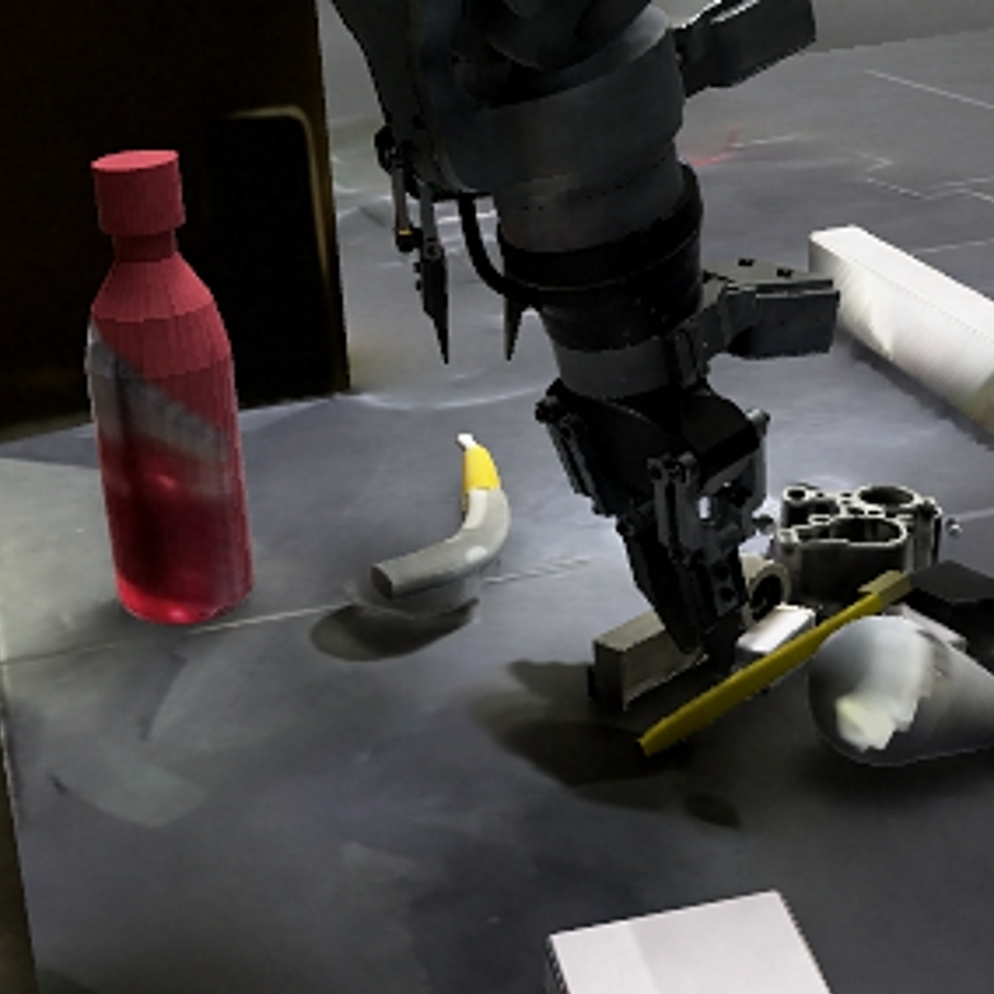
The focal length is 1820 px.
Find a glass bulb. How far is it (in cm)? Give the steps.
Position in the image: (915, 712)
Endpoints: (931, 630), (931, 759)
Span in pixels = 759 - 630 = 129 px
Real span ~ 4.9 cm
Depth = focal length * real span / span in pixels = 1820 * 4.9 / 129 = 69.1 cm
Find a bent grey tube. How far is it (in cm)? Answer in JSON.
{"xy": [460, 565], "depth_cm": 88.1}
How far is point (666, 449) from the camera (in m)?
0.636
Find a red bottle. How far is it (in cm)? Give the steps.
Position in the image: (187, 467)
Endpoints: (141, 235), (194, 622)
Span in pixels = sqrt((194 - 141)**2 + (622 - 235)**2) = 391 px
Real span ~ 18.3 cm
Depth = focal length * real span / span in pixels = 1820 * 18.3 / 391 = 85.2 cm
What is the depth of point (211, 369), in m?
0.823
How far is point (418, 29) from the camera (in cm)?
53.6
